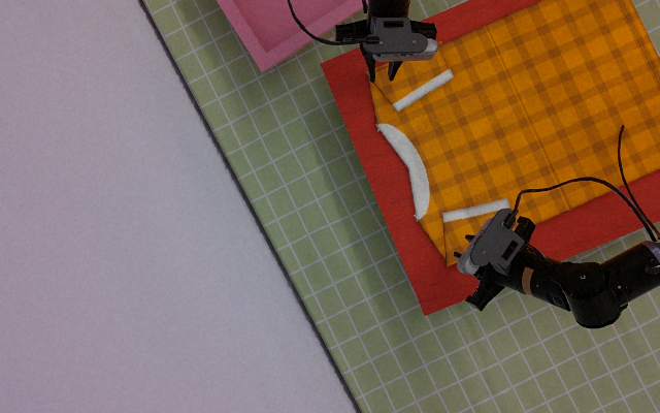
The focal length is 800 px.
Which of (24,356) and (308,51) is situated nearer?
(24,356)

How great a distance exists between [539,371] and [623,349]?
13.9 cm

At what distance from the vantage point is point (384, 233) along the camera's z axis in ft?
4.39

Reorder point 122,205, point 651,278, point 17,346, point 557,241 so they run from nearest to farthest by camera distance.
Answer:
point 17,346, point 122,205, point 651,278, point 557,241

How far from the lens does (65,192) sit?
55.8 cm

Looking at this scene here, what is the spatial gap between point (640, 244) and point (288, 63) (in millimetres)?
655

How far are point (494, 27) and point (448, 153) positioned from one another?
0.692 feet

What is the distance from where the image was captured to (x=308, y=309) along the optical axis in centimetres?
134.2

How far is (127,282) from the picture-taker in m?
0.58

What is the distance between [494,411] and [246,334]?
0.60 metres

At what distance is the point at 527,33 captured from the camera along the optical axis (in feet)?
4.12

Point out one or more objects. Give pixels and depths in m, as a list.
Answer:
- board (395, 191): 1.263 m

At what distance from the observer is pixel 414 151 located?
4.131ft

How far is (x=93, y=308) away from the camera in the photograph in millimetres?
498

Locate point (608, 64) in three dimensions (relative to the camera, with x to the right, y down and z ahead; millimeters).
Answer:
(432, -220, 1244)

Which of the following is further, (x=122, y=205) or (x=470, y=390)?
(x=470, y=390)

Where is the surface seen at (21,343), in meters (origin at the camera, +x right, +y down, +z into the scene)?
(-0.150, 0.066, 0.390)

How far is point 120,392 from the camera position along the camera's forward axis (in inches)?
18.53
